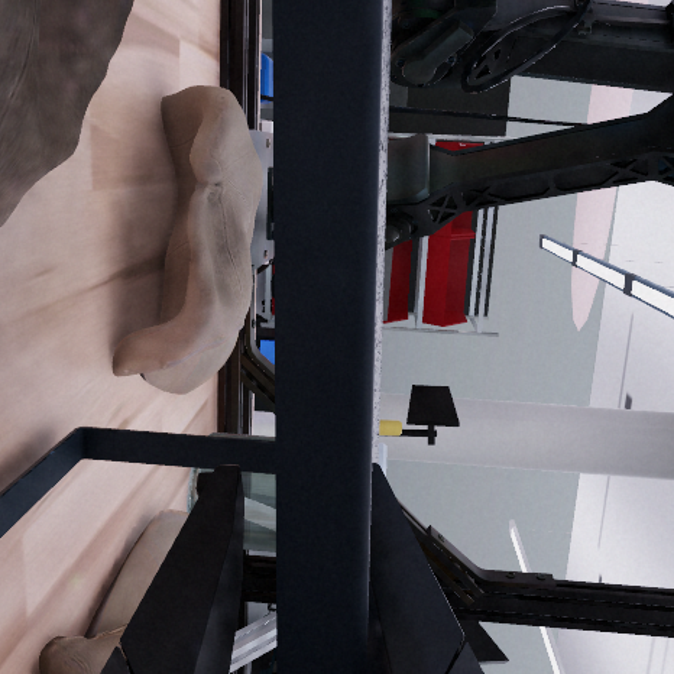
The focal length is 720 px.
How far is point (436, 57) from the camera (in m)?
0.429
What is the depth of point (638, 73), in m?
0.457
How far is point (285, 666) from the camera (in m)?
0.093
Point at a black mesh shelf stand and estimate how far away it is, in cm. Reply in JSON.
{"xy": [321, 49], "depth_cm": 7.6}
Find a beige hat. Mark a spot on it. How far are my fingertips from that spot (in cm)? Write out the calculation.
Where the fingertips would meet: pixel (298, 485), depth ≈ 12.3 cm
Beige hat: pixel (204, 287), depth ≈ 37.5 cm
Ahead = object depth - fingertip depth = 37.5 - 12.3 = 25.2 cm
Right of the fingertips ≈ -5.6 cm
Down from the fingertips ≈ -4.8 cm
Distance = √(ahead² + right² + down²) = √(25.2² + (-5.6)² + (-4.8)²) = 26.3 cm
